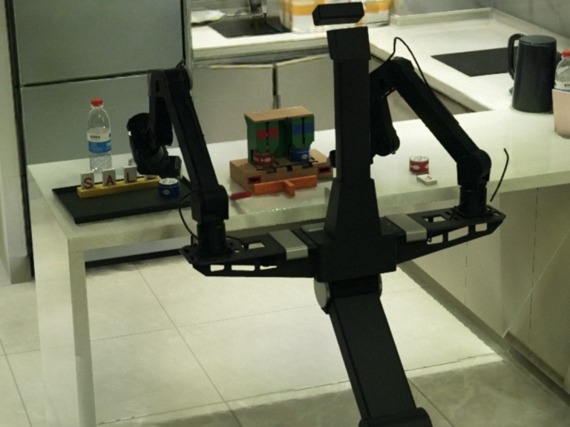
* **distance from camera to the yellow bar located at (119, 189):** 3.59 meters
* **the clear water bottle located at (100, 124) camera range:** 3.70 meters
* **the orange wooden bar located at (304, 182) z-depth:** 3.61 meters
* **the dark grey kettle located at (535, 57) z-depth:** 4.19 meters
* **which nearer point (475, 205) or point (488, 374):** point (475, 205)
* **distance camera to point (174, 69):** 3.14 meters
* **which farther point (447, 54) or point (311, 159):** point (447, 54)
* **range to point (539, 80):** 4.21 meters
